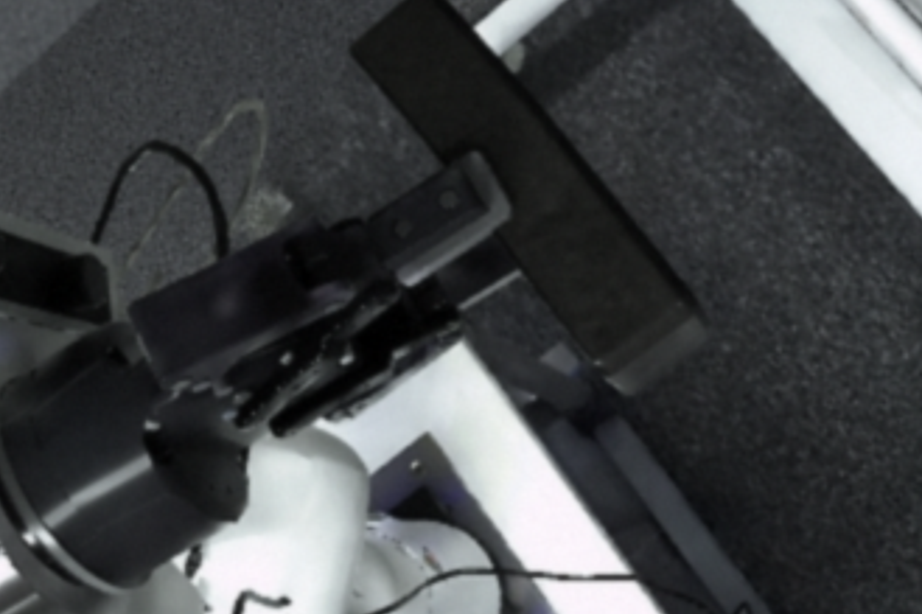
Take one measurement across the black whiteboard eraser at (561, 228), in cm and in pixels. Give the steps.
Actual size ~ 12.7 cm
Opposite edges: (386, 11), (672, 365)
Size in pixels = sqrt((672 - 386)**2 + (365 - 11)**2) = 455 px
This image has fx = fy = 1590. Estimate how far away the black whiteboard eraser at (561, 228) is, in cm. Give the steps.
Distance = focal length * actual size / size in pixels = 1590 * 12.7 / 455 = 44.4 cm
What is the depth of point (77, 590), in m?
0.49
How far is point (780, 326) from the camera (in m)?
2.10
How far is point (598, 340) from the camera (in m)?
0.42
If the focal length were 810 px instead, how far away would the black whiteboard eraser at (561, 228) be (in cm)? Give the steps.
Distance = focal length * actual size / size in pixels = 810 * 12.7 / 455 = 22.6 cm
